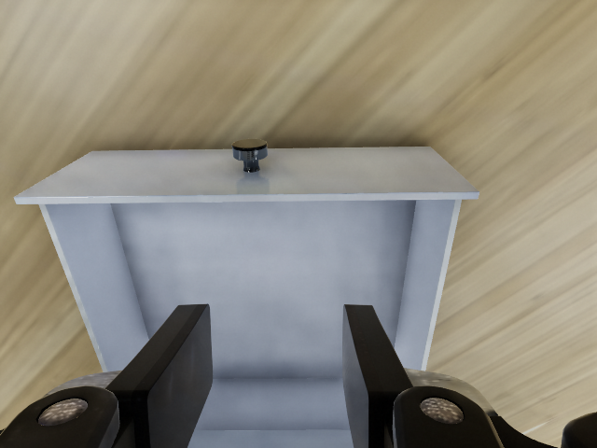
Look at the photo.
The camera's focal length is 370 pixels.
1. Say the depth of pixel (90, 161). Measure in cm. Just the number.
16
2. Please report the distance between the lens and pixel (314, 365). Measure in cm. Just the number.
24
3. Which one is closer to the lens, pixel (340, 179) or pixel (572, 284), in this image?
pixel (340, 179)
4. How much distance separates the camera from pixel (83, 88)? Measure in cm. Just the number.
16
5. depth of pixel (308, 329)
Measure in cm. Just the number.
22
6. I'd like the distance from the camera to pixel (89, 176). Measure in cm. Just the number.
14
7. What's the distance between pixel (90, 161) and pixel (308, 329)? Measure in cm. Just the number.
15
